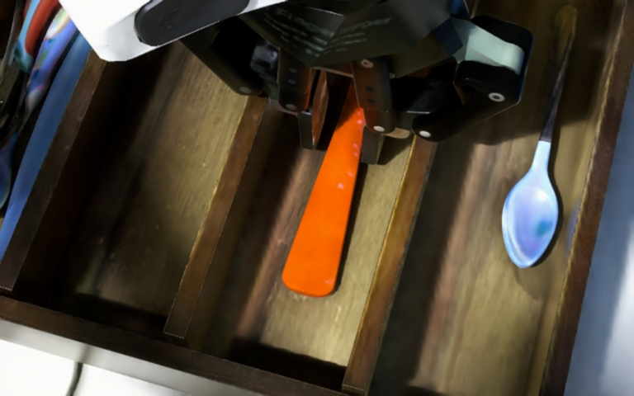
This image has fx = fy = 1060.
Q1. Roughly how far is the orange spoon at column 333, row 207 from the utensil at column 12, row 82 in the actual scene? Give it in cm. No need to be exact.
A1. 15 cm

Q2. I want to know how far the small spoon at column 527, row 205 is from the camera. Give it in cm. No need to be exact.
A2. 45 cm

Q3. depth from camera for the surface at column 577, row 300
Give it in cm. No need to be exact.
A3. 40 cm

Q4. In this picture, how far from the camera is the surface at column 160, row 152? Give it in cm. No need to be exact.
A4. 47 cm

